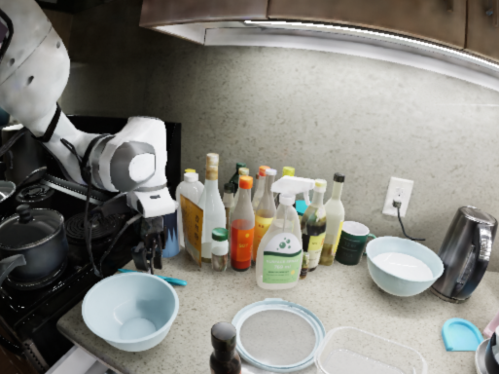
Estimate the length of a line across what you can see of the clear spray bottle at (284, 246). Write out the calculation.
Actual span ≈ 9.7 cm
Edges: (258, 246), (302, 246)
Span in pixels = 302 − 258 = 44 px
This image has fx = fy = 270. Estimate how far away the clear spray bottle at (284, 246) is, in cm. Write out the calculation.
Distance from the camera = focal length × actual span / span in pixels = 270 × 9.7 / 44 = 59.5 cm
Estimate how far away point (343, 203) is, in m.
0.800
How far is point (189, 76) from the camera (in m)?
0.791
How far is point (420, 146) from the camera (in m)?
0.703
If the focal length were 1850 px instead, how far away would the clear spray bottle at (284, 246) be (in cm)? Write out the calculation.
Distance from the camera = focal length × actual span / span in pixels = 1850 × 9.7 / 44 = 407.8 cm
